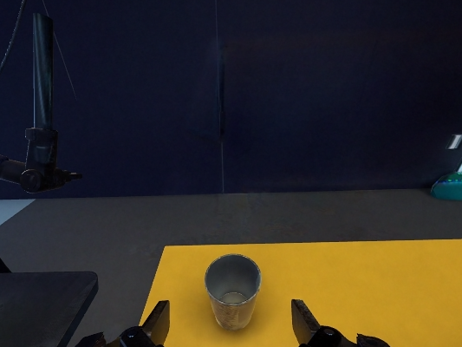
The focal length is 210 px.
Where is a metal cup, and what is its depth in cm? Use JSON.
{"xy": [238, 284], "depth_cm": 29.0}
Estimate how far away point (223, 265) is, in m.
0.273
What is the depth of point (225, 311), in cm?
22.6
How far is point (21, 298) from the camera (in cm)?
30.3
